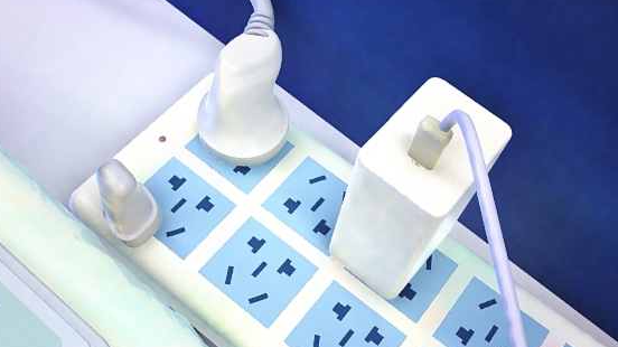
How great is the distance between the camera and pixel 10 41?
33.7cm

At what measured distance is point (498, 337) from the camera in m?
0.26

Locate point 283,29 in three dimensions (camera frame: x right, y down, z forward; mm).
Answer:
(-11, -64, 306)

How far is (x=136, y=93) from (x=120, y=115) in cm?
1.4

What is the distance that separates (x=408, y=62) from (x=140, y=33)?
0.497ft

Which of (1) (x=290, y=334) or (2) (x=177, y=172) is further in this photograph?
(2) (x=177, y=172)

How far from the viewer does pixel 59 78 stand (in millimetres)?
329

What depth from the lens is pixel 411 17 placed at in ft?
0.81

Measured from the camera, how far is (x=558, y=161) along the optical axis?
24.5 cm

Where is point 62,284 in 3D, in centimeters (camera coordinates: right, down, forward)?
(-8.3, 3.7, 23.2)

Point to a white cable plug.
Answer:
[430,155]

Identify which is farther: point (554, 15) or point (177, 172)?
point (177, 172)

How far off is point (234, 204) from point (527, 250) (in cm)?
12.6

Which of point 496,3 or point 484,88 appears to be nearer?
point 496,3

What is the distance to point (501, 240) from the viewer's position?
0.502 ft

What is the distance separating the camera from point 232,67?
26.0 cm

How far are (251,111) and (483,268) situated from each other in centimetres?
10.9

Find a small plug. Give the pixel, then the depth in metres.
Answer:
(119,206), 0.234 metres

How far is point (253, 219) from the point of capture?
269 millimetres
